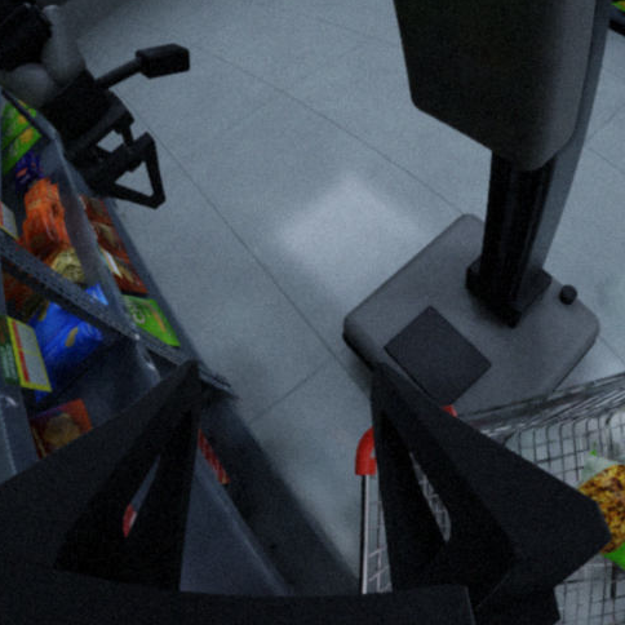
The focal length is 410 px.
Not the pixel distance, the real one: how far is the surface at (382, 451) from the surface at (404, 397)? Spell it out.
Two centimetres.

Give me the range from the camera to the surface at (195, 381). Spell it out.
Eleven centimetres.

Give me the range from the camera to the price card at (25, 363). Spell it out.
Thirty-seven centimetres.

